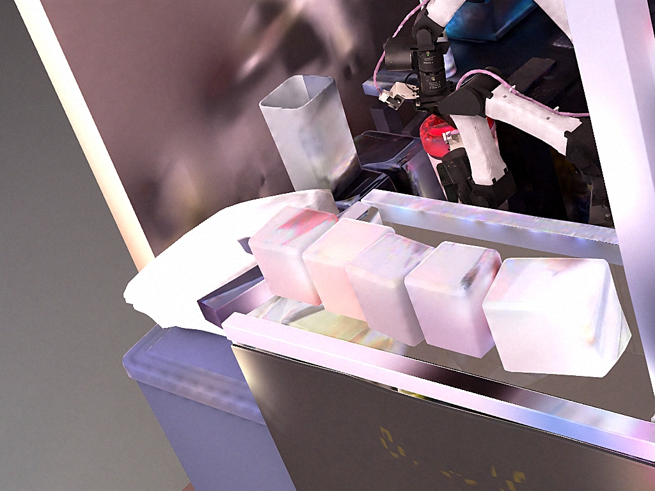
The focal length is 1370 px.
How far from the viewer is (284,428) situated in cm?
258.0

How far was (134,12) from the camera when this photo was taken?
10.381 feet

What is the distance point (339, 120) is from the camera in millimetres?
3093

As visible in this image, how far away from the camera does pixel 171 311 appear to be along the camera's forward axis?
2702 millimetres

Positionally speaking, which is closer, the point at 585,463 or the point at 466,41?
the point at 585,463

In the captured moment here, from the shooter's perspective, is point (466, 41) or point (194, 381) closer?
point (194, 381)

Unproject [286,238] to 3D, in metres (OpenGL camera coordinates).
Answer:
(-0.073, 0.013, -2.439)

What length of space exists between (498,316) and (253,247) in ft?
1.840

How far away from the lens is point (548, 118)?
2640 mm

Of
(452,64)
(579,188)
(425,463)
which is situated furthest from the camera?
(579,188)

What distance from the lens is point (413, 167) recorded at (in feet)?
10.534

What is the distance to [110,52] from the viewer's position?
10.281 feet

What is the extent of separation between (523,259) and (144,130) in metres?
1.349

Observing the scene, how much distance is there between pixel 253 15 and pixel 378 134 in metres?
0.438

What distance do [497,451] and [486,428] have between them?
0.045m

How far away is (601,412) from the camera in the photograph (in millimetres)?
2001

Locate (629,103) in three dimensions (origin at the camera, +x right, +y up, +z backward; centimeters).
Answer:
(33.8, 15.9, -153.3)
